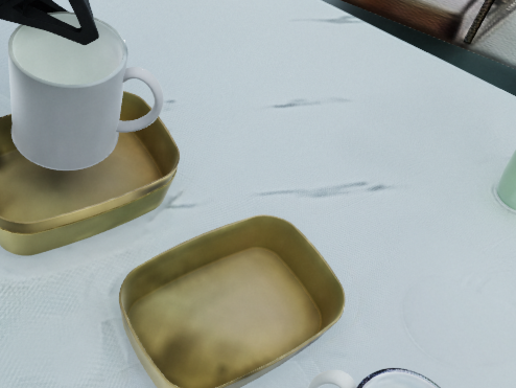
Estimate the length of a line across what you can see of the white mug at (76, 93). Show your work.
Real span ≈ 11.1 cm
Edge pixels: (10, 101), (160, 85)
Span in pixels = √((160 − 10)² + (101 − 85)²) = 151 px
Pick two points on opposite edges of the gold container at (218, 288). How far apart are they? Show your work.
Real span ≈ 12.5 cm
Edge pixels: (195, 236), (266, 373)
Span in pixels = √((266 − 195)² + (373 − 236)²) = 154 px
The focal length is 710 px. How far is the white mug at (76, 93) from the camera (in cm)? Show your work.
Distance = focal length × real span / span in pixels = 710 × 11.1 / 151 = 52.2 cm
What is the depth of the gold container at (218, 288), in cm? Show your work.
Distance = focal length × real span / span in pixels = 710 × 12.5 / 154 = 57.6 cm
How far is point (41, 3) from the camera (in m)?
0.542
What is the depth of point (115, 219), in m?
0.601
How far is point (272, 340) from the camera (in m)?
0.574
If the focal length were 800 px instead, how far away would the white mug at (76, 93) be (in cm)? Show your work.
Distance = focal length × real span / span in pixels = 800 × 11.1 / 151 = 58.8 cm
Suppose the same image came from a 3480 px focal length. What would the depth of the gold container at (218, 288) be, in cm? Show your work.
Distance = focal length × real span / span in pixels = 3480 × 12.5 / 154 = 282.5 cm
